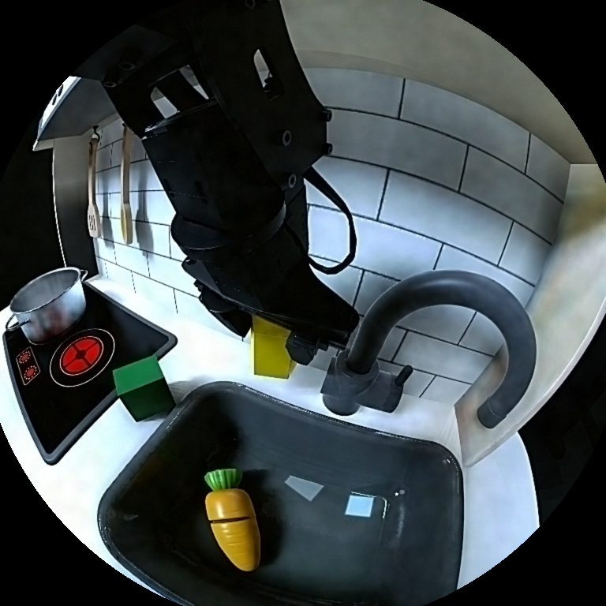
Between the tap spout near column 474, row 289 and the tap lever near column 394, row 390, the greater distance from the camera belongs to the tap lever.
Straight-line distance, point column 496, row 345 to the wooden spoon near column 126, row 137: 412 millimeters.
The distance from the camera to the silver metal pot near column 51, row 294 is 184 millimeters.
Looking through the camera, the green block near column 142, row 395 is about 121 millimeters away.
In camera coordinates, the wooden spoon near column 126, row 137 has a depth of 136 millimeters.
